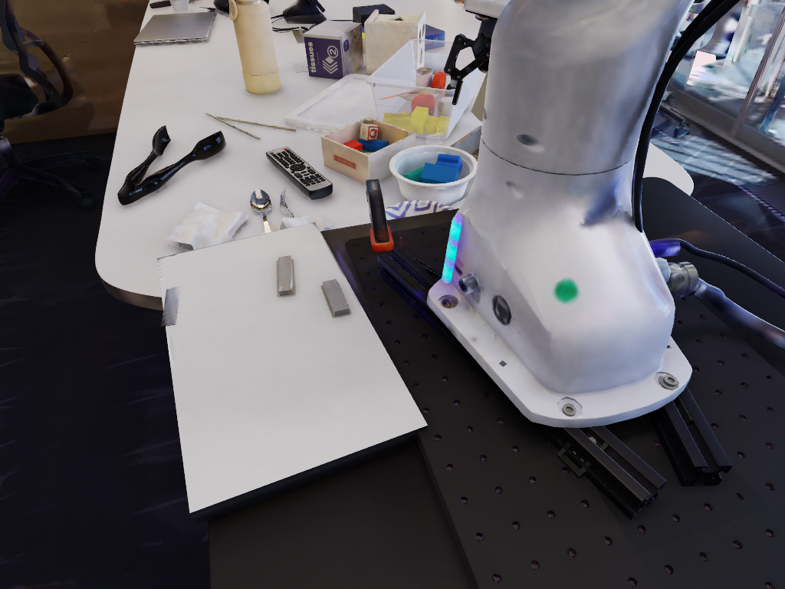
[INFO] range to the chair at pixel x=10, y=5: 1.9 m
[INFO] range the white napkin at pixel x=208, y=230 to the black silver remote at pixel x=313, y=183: 0.2 m
